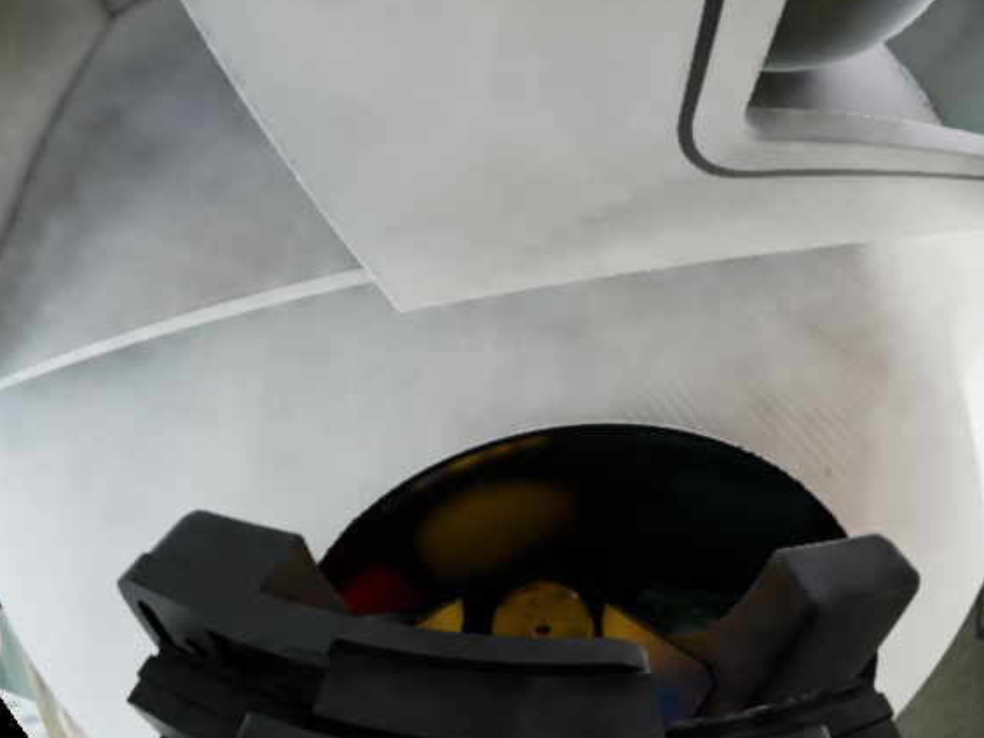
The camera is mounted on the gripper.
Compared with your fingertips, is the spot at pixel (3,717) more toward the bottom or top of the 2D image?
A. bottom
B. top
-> A
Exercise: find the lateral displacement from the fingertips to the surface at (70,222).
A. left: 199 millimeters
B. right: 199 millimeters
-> A
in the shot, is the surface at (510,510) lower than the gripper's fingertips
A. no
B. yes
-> A
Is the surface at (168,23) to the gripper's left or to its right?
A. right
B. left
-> B
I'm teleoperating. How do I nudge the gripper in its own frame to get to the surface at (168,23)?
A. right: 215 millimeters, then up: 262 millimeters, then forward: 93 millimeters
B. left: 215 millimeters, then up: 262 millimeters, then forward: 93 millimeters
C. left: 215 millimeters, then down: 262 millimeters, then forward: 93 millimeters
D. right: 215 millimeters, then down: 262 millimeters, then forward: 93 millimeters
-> B
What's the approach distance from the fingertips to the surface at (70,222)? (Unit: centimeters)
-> 1.7 centimeters
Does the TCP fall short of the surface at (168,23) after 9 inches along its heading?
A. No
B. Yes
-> A
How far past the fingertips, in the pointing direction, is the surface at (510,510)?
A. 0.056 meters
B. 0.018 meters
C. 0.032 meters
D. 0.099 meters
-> B
